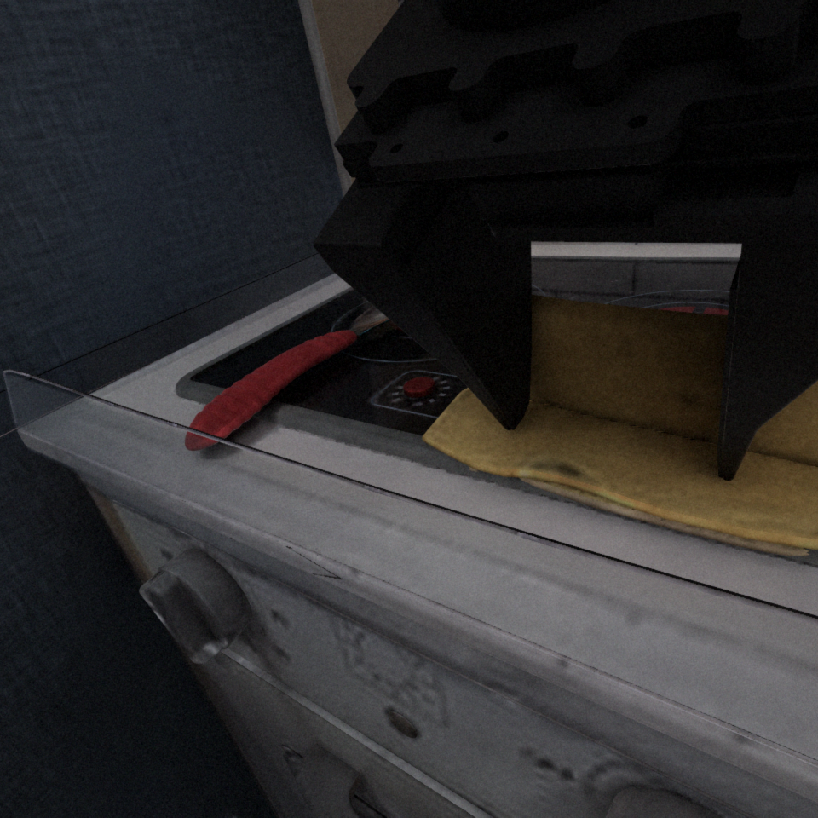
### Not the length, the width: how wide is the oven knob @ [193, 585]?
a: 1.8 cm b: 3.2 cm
b

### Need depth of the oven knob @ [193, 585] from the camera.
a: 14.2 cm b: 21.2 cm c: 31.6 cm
b

